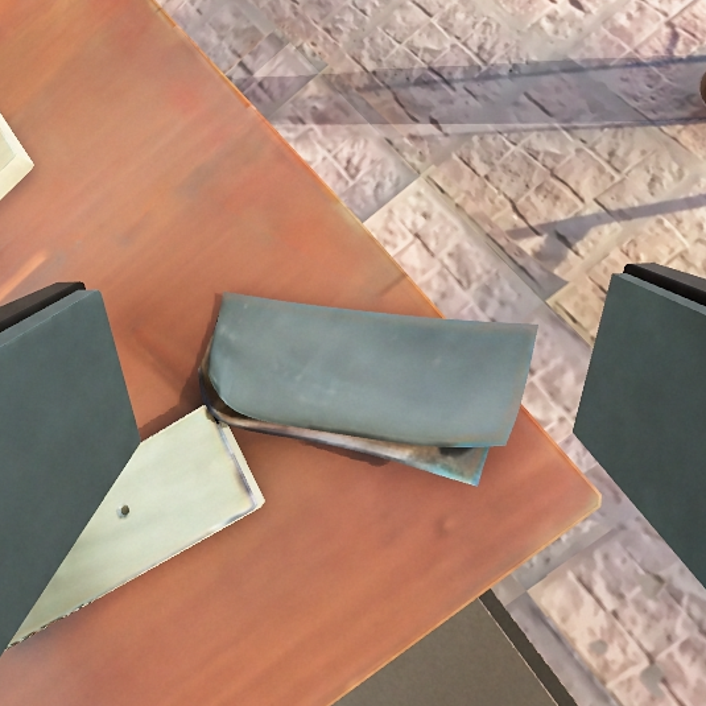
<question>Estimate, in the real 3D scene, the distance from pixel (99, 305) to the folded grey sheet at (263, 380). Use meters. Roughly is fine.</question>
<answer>They're about 0.11 m apart.</answer>
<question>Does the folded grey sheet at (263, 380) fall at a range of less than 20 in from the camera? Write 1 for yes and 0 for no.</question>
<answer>1</answer>
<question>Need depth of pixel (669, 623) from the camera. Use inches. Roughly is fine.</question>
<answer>Somewhere near 31 in.</answer>
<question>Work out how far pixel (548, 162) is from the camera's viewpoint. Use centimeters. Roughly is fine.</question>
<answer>96 cm.</answer>
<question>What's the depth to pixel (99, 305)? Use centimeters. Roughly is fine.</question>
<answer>I'd estimate 6 cm.</answer>
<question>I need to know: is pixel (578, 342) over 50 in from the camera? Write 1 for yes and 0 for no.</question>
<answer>0</answer>
